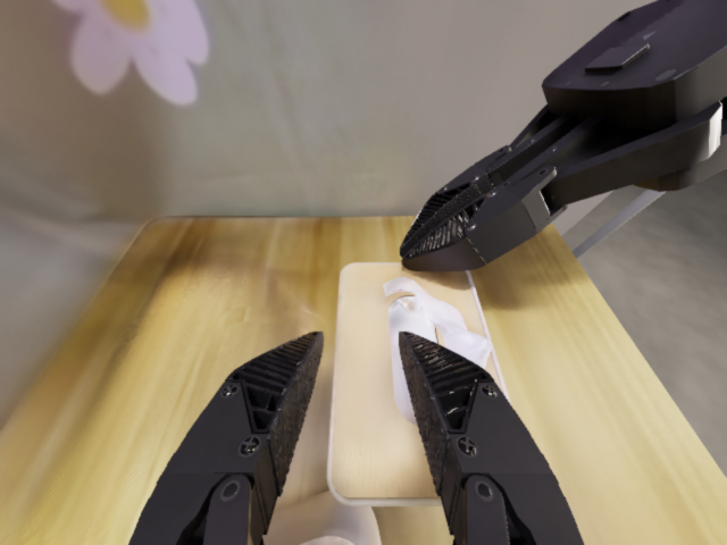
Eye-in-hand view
<question>Does the tissue box near x=344, y=500 or the point at x=315, y=148 sit farther from the camera?
(a) the point at x=315, y=148
(b) the tissue box near x=344, y=500</question>
<answer>(a)</answer>
<question>What's the as-the-crow-flies distance from the white tissue near x=456, y=334 to the tissue box near x=344, y=500?
(a) 0.101 metres
(b) 0.071 metres</question>
<answer>(a)</answer>
<question>Am I right that the white tissue near x=456, y=334 is closer to the camera than the point at x=125, y=84, or not?
(a) Yes
(b) No</question>
<answer>(a)</answer>
<question>How far off is the point at x=529, y=65 from the point at x=253, y=105?
(a) 0.304 metres
(b) 0.547 metres</question>
<answer>(a)</answer>
<question>need distance the point at x=315, y=148 to the point at x=483, y=253
(a) 0.284 metres
(b) 1.084 metres
(c) 0.693 metres
(d) 0.443 metres</question>
<answer>(a)</answer>
<question>Who is nearer to the camera, the point at x=253, y=105 or the point at x=253, y=396?
(a) the point at x=253, y=396
(b) the point at x=253, y=105</question>
<answer>(a)</answer>
<question>Along the viewing direction, how far away is the point at x=529, y=65?
(a) 0.241 metres
(b) 0.125 metres</question>
<answer>(a)</answer>
<question>what's the real distance the point at x=253, y=396 to the point at x=125, y=84
(a) 0.219 metres
(b) 0.308 metres</question>
<answer>(b)</answer>
